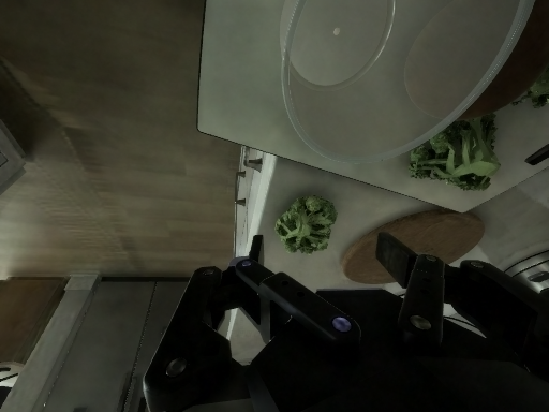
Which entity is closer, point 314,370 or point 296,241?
point 314,370

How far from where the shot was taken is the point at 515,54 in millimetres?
87

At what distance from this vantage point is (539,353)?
0.066 m

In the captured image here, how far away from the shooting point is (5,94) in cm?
92.7

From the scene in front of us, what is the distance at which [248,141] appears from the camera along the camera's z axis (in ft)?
0.496

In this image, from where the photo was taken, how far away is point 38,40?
2.655 feet

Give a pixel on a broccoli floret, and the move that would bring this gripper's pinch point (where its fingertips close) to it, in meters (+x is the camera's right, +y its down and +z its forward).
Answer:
(448,165), offset (0.091, -0.054, -0.017)

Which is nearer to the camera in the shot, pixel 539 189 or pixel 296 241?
pixel 296 241

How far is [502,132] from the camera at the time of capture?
166 mm

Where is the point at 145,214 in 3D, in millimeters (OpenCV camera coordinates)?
(-921, 57, 1535)

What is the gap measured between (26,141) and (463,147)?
5.524 feet

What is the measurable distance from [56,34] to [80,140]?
45.9 cm

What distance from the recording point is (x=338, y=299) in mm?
90

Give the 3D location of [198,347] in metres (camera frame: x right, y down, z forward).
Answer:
(-0.024, 0.044, 0.067)

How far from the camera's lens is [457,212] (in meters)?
0.241

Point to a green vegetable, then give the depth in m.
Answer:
(320, 215), 0.193 m

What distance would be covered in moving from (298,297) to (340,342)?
2.1 centimetres

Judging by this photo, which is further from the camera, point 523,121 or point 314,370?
point 523,121

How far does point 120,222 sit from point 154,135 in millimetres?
834
